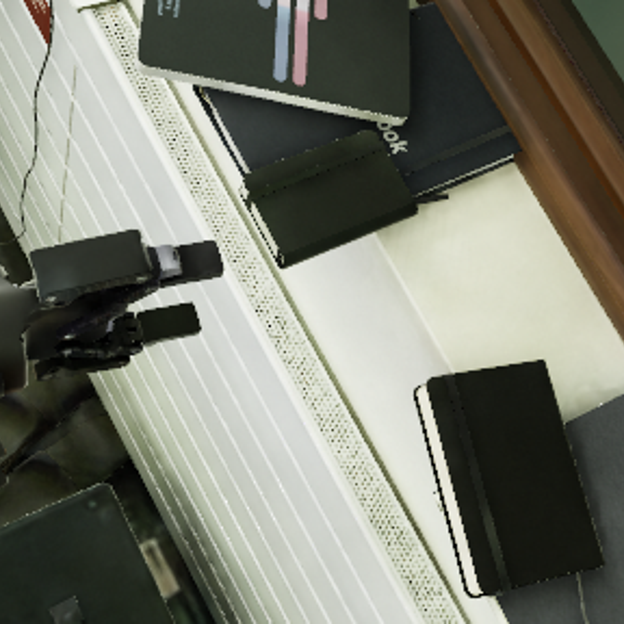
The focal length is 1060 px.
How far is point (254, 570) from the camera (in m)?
1.207
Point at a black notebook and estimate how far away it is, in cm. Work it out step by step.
Position in the image: (365, 191)
Opposite edges: (324, 145), (361, 238)
Size in the image = √((361 - 324)² + (238 - 145)²) = 100 px
Physical size ≈ 7.0 cm
Distance = focal length × physical size / size in the image = 1060 × 7.0 / 100 = 74.2 cm
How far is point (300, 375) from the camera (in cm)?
89.8
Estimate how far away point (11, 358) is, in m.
0.575
